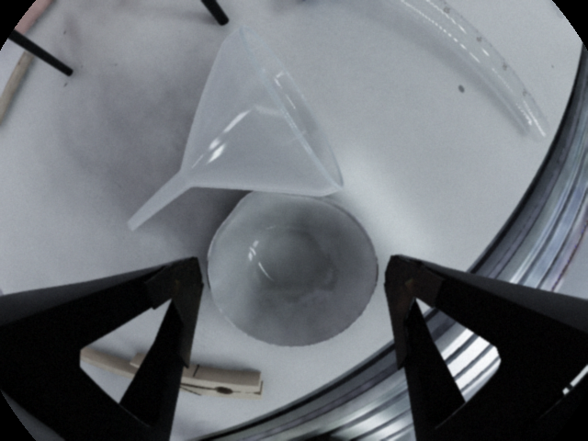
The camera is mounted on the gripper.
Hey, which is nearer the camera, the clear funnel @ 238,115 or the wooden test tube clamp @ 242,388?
clear funnel
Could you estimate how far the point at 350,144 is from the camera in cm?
9.8
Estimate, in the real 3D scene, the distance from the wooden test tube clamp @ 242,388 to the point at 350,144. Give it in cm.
14.6
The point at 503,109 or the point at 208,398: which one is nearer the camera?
point at 503,109
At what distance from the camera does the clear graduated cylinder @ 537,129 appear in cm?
7.7
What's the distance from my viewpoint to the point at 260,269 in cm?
10.6
